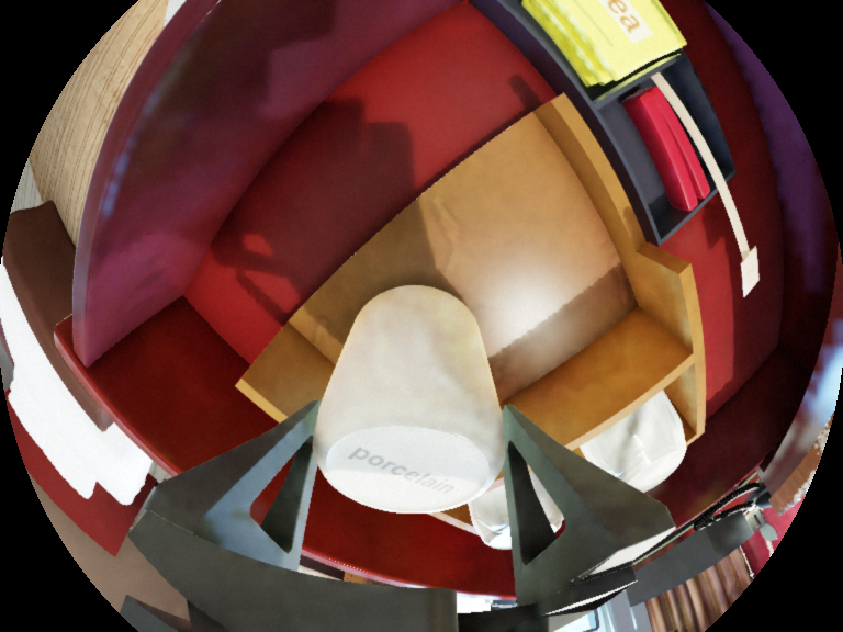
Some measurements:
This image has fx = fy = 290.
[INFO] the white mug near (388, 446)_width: 6.1cm
